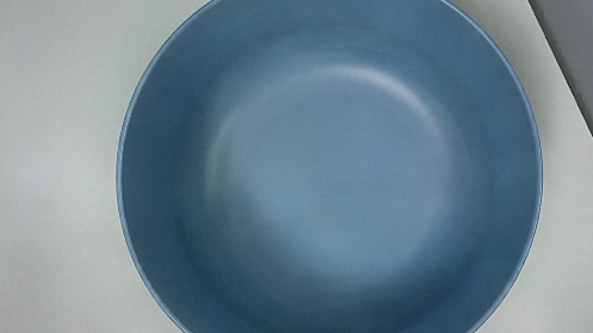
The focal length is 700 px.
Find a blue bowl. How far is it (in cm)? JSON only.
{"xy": [365, 146], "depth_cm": 23.7}
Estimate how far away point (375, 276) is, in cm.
23.1
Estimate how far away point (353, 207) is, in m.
0.234
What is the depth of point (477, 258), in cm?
21.6
